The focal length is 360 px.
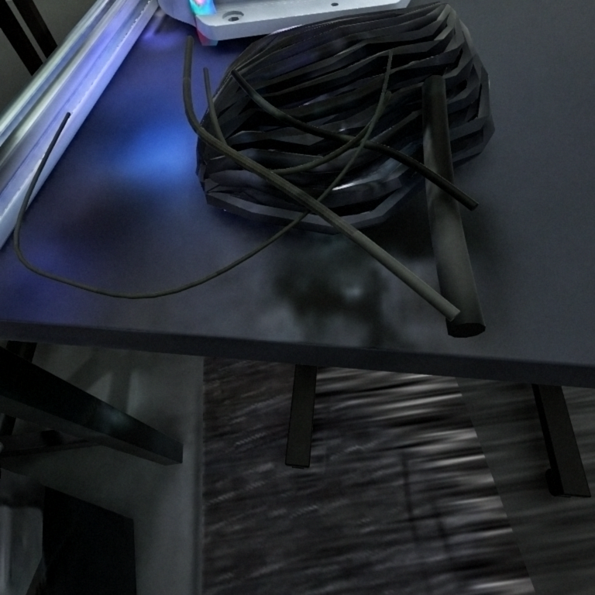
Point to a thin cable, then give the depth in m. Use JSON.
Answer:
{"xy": [295, 223], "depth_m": 0.116}

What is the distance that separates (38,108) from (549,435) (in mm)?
1098

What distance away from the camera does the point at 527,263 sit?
175mm

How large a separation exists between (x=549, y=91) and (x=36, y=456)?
127.2cm

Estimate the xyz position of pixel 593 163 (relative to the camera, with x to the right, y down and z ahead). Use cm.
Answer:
(17.1, -7.8, 20.8)

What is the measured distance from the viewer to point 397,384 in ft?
3.374

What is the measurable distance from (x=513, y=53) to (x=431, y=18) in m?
0.082

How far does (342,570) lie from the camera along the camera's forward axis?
2.668ft

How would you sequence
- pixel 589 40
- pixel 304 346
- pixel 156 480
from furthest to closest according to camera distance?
1. pixel 156 480
2. pixel 589 40
3. pixel 304 346

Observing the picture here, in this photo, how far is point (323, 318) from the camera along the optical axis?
0.538 feet

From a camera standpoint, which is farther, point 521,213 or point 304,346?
point 521,213

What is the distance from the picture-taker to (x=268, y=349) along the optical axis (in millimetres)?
167

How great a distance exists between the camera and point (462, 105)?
196 millimetres

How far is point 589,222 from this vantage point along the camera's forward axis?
186mm

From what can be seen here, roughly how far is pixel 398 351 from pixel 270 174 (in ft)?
0.296

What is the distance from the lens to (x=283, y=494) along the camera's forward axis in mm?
897

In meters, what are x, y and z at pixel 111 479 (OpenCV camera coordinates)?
(-0.484, 0.472, 0.934)

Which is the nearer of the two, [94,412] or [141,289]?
[141,289]
